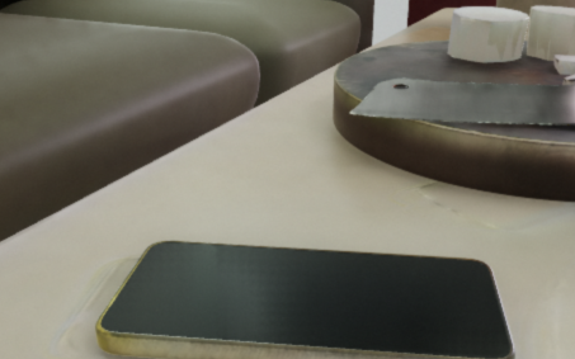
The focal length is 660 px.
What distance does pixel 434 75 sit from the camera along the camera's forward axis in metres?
0.53

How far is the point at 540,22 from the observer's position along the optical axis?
22.60 inches

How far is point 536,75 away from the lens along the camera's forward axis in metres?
0.53

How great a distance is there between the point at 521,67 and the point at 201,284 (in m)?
0.38

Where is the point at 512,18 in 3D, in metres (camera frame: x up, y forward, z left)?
(0.137, 0.560, -0.192)

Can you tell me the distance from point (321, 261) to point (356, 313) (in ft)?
0.14

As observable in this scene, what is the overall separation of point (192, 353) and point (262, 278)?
52mm

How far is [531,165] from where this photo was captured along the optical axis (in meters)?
0.39

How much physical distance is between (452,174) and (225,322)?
0.683ft

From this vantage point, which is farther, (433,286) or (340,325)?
(433,286)

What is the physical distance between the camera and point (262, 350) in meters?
0.25

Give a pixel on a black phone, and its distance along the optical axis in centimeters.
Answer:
[286, 294], 27.9 centimeters

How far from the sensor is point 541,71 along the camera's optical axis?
539 mm

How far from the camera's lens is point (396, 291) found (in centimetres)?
28.1

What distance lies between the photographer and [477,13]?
1.892 feet

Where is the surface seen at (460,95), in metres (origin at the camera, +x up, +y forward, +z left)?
(0.058, 0.453, -0.120)
